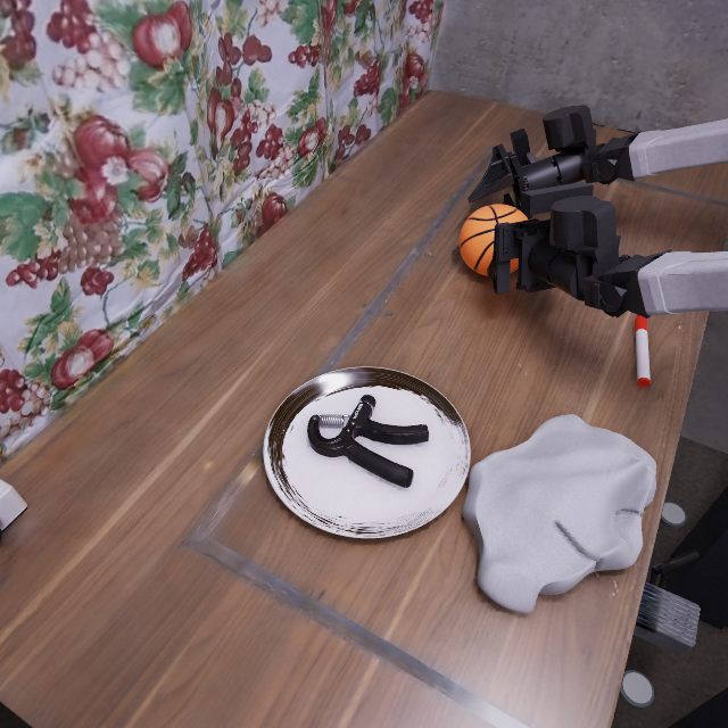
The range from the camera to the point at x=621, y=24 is 125.7 cm.
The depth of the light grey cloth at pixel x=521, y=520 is 65.0 cm.
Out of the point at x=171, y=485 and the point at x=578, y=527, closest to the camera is the point at x=578, y=527.
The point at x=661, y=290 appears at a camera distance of 65.2 cm.
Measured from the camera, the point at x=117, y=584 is 65.6 cm away.
